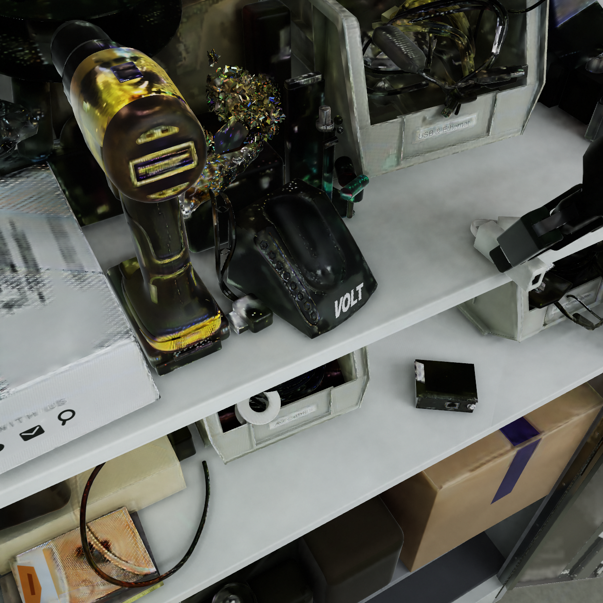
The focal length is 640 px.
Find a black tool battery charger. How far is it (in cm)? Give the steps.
Location: (290, 265)
Opposite edges: (255, 201), (332, 329)
Apparent span = sqrt((332 - 255)^2 + (329 - 201)^2) = 149 px
Physical span ≈ 11.9 cm
Depth = focal length * physical span / apparent span = 640 * 11.9 / 149 = 51.1 cm
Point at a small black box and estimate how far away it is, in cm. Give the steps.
Location: (447, 395)
Opposite edges: (415, 383), (476, 388)
Apparent span = sqrt((476 - 415)^2 + (388 - 383)^2) = 61 px
Physical span ≈ 8.0 cm
Depth = focal length * physical span / apparent span = 640 * 8.0 / 61 = 83.9 cm
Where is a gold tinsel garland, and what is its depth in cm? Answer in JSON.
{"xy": [253, 116], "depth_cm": 50.2}
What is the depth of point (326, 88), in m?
0.620
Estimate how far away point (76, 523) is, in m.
0.701
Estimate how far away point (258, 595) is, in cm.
97.4
